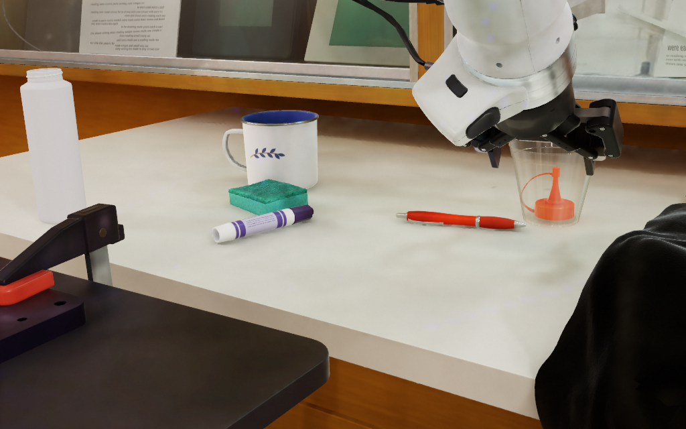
Question: Distance from camera: which is greater, pixel (512, 286) or pixel (402, 244)?
Answer: pixel (402, 244)

Question: Find the distance between the red pen located at (451, 220) and pixel (463, 247). (in cm)
Answer: 6.5 cm

Question: Less than 50 cm between the lens and the white bottle located at (60, 161)?
Answer: no

Question: Range to the red pen located at (451, 220)? (in cm)
Answer: 87.2 cm

Question: Please report the distance between the lens and pixel (279, 151). (in cm)
Answer: 100.5 cm

Question: By how much does the camera's distance to pixel (234, 103) exceed its distance to pixel (463, 247)? (in cm)
Answer: 87.5 cm

